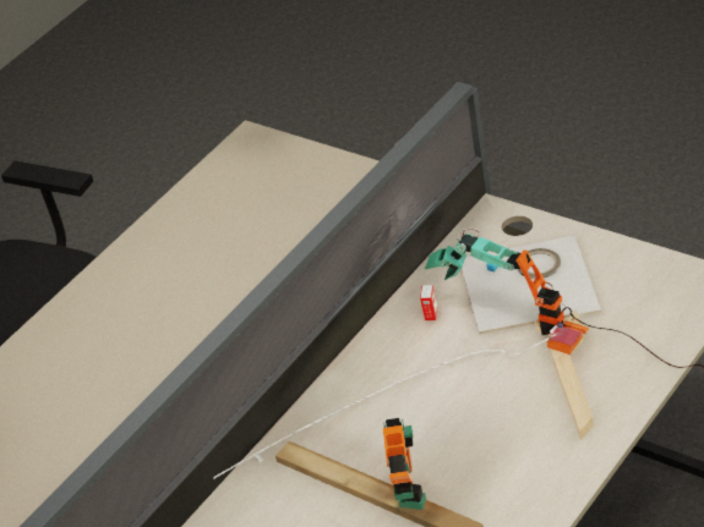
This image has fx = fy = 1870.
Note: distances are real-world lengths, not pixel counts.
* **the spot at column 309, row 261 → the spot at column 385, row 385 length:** 0.4 m
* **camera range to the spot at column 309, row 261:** 4.2 m
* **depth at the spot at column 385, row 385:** 4.3 m
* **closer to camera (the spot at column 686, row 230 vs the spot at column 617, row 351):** the spot at column 617, row 351
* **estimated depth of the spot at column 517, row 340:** 4.4 m
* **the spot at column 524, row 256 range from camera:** 4.2 m
